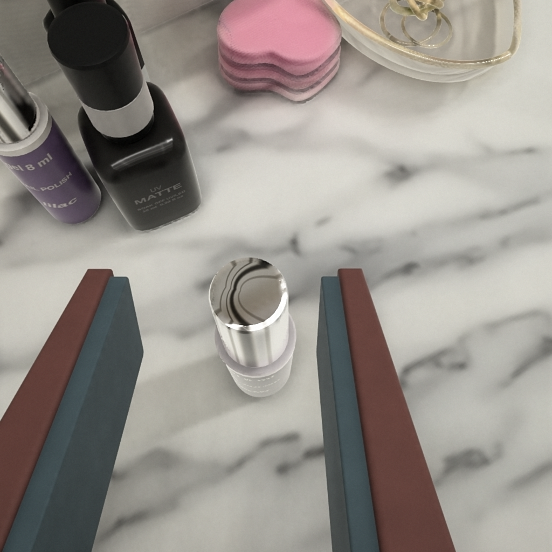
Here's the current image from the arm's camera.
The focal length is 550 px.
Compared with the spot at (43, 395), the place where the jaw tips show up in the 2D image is higher.
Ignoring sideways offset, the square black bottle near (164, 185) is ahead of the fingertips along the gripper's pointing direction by 8 cm.
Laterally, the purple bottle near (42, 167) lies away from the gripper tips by 6 cm to the left.
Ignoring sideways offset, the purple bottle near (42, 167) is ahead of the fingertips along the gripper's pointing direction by 7 cm.
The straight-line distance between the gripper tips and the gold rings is 17 cm.
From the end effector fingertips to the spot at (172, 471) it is 9 cm.
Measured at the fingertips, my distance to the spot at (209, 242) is 10 cm.
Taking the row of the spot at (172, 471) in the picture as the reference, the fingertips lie above it.
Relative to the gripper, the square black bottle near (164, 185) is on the left.
